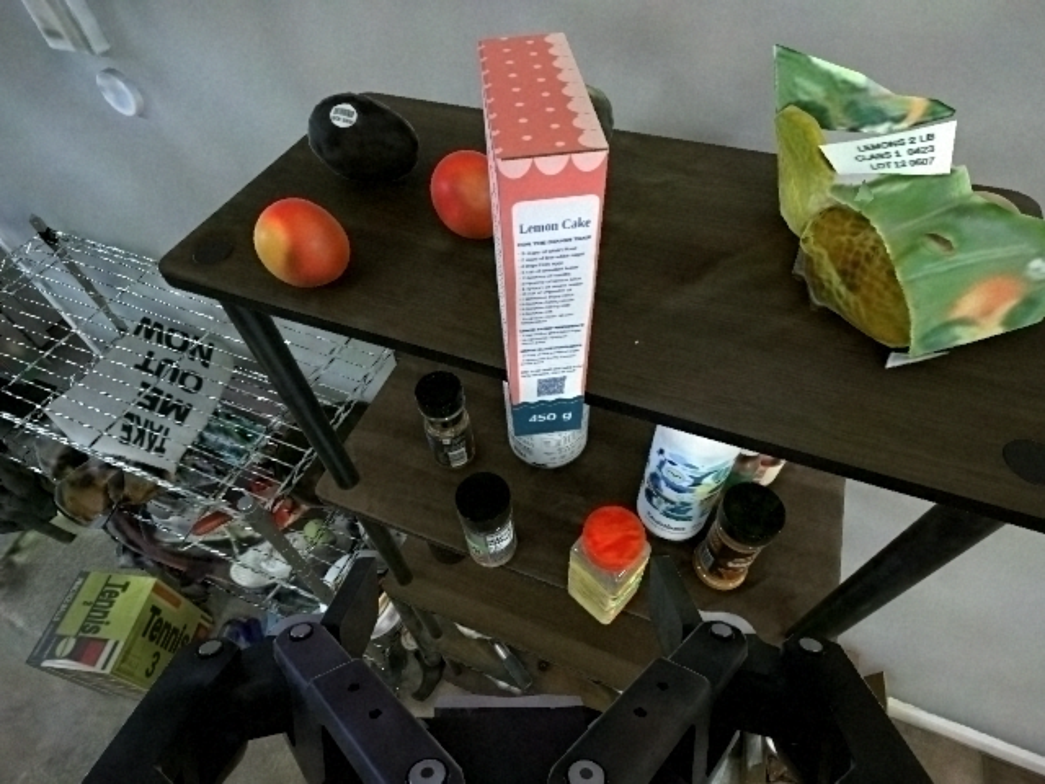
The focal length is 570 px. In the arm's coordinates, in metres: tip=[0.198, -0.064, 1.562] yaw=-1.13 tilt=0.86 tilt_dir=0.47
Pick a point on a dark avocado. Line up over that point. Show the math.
Dark avocado: at (361, 121)
Where the gripper would land: below the picture
Offset right in the picture ≈ -0.118 m
Offset up in the picture ≈ 0.348 m
Picture right, in the arm's axes = (cos(yaw), sin(yaw)) = (cos(-1.13), sin(-1.13)) = (0.427, -0.904)
Picture up, in the arm's axes = (-sin(yaw), cos(yaw)) = (0.904, 0.427)
Move = offset right × picture right + offset up × picture up = -0.118 × (0.427, -0.904) + 0.348 × (0.904, 0.427) = (0.264, 0.255) m
New position = tip + move = (0.198, -0.064) + (0.264, 0.255) = (0.462, 0.191) m
Length of the move = √(0.264² + 0.255²) = 0.367 m
Already lined up (within 0.02 m)? 0.367 ≥ 0.02, so no
